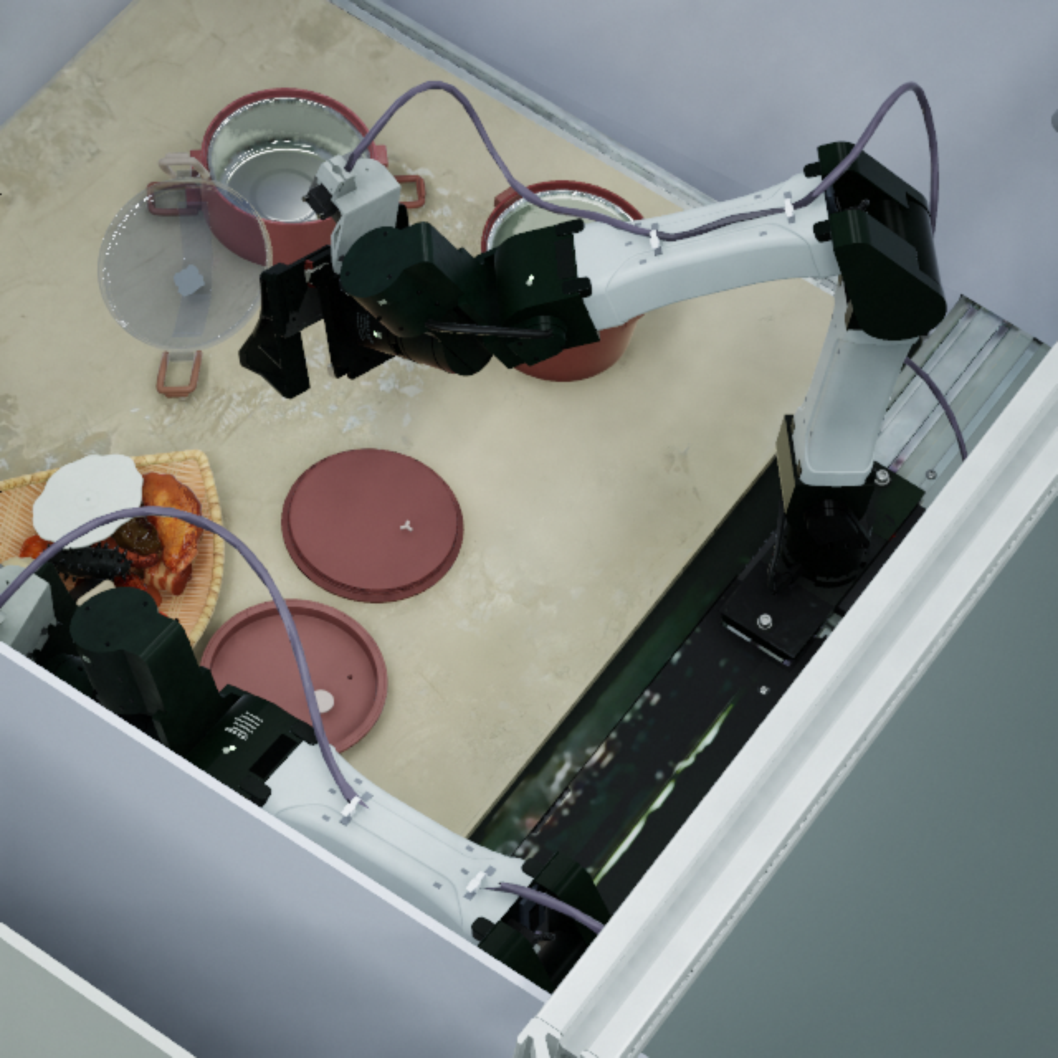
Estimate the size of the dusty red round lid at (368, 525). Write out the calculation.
Real size ≈ 14.5 cm
Edges: (281, 525), (464, 525)
Size in pixels = 464 - 281 = 183 px
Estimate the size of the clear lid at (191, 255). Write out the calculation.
Real size ≈ 14.4 cm
Edges: (129, 333), (241, 195)
Size in pixels = sqrt((241 - 129)^2 + (333 - 195)^2) = 178 px
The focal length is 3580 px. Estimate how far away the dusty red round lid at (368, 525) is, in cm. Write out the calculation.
Depth = focal length * real size / size in pixels = 3580 * 14.5 / 183 = 283.7 cm
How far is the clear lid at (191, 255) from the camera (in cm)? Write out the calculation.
Depth = focal length * real size / size in pixels = 3580 * 14.4 / 178 = 289.6 cm
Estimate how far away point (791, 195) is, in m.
2.47
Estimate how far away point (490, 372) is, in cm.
292.4
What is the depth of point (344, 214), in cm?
254.6
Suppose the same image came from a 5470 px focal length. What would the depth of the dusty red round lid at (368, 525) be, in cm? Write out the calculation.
Depth = focal length * real size / size in pixels = 5470 * 14.5 / 183 = 433.4 cm
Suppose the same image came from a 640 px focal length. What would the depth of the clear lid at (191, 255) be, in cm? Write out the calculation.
Depth = focal length * real size / size in pixels = 640 * 14.4 / 178 = 51.8 cm
